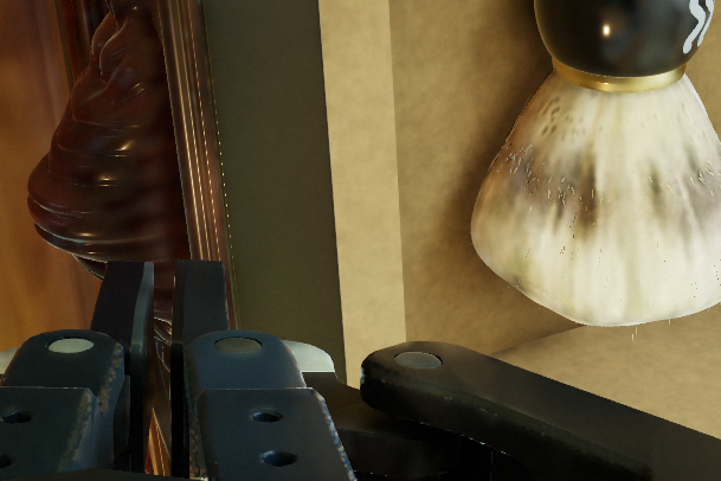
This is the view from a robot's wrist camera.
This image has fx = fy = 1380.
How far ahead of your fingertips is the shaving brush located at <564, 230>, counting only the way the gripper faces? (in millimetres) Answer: about 88 millimetres
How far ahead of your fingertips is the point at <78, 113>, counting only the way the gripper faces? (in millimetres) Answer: about 60 millimetres
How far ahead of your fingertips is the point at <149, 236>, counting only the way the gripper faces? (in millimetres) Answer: about 55 millimetres
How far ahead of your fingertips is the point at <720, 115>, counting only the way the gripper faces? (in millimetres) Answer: about 133 millimetres
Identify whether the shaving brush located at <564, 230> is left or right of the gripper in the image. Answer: right
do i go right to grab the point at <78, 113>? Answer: no
